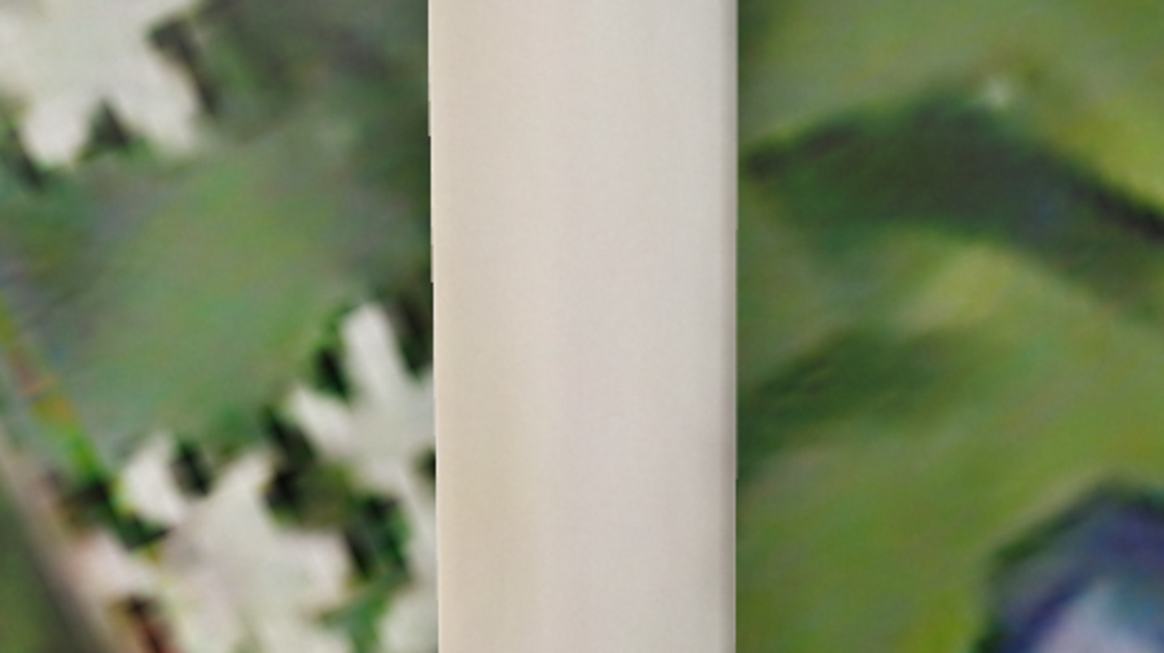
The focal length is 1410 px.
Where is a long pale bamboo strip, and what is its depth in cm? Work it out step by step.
Position in the image: (573, 588)
Edges: (436, 484), (735, 484)
Apparent size = 735 - 436 = 299 px
Physical size ~ 1.9 cm
Distance from the camera = focal length * physical size / apparent size = 1410 * 1.9 / 299 = 9.0 cm
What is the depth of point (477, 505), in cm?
8.8
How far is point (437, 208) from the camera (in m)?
0.087
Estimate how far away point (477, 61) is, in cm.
8.5
